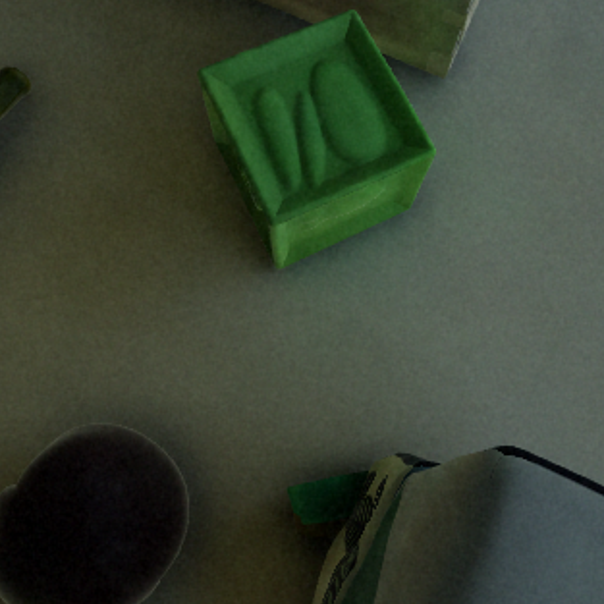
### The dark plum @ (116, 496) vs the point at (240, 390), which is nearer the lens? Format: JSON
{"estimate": "dark plum @ (116, 496)"}

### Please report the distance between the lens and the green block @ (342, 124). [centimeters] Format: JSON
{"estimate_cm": 23}

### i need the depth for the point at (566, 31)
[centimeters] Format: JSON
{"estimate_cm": 30}

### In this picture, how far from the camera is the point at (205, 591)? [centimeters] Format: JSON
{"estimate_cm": 26}

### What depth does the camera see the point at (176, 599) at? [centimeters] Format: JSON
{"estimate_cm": 26}

